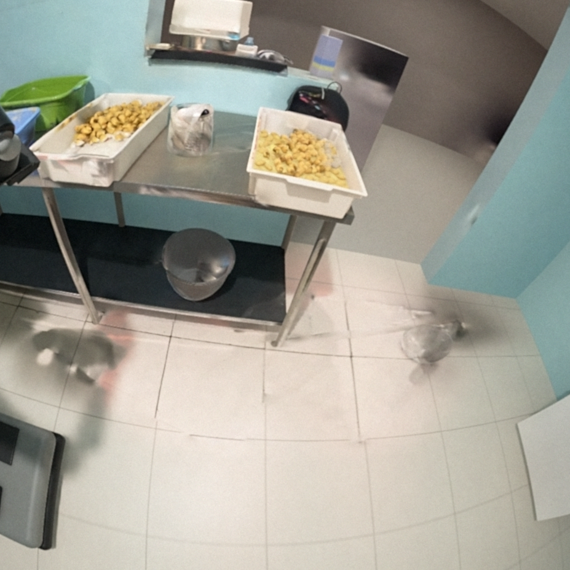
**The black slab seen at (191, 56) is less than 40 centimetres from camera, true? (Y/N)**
N

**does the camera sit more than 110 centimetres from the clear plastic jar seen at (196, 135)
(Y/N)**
N

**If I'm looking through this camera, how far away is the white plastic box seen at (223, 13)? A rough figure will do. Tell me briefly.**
About 82 centimetres from the camera.

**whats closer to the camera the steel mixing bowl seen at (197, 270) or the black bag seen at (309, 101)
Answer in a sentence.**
That's the black bag.

